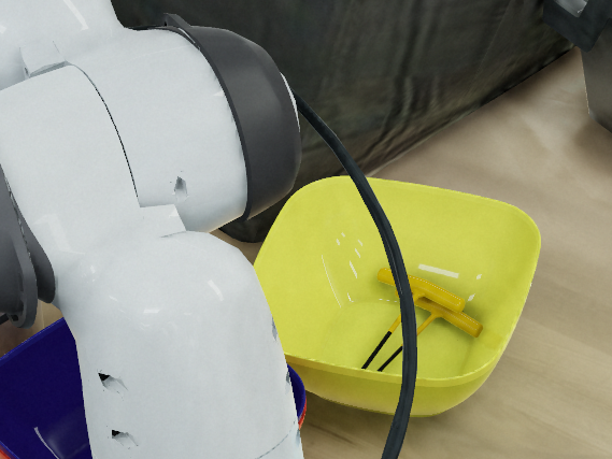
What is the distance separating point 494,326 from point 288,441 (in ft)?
2.78

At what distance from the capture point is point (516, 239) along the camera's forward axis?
301.3 centimetres

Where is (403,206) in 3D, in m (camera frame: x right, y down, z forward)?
(0.072, -0.017, 3.042)

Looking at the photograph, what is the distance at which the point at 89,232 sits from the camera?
2142mm

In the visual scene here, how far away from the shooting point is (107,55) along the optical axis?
219.1 cm

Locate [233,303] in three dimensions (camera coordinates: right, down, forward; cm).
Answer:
(-3.7, 3.8, 212.0)

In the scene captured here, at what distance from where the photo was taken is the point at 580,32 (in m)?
3.12

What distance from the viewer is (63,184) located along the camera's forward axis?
7.012 feet

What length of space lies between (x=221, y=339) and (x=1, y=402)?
0.81 metres

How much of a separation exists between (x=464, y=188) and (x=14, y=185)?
1.05m

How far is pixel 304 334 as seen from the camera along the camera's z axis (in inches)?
118.61

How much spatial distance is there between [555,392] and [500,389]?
40mm

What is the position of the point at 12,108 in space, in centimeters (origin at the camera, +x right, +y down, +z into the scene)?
(-15.2, -6.3, 215.4)

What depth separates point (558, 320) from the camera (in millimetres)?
3040

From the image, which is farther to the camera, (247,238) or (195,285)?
(247,238)

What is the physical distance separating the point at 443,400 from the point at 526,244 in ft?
0.52

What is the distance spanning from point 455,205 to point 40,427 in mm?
351

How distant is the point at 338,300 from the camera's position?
10.009 feet

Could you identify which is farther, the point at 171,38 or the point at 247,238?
the point at 247,238

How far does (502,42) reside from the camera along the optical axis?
10.318ft
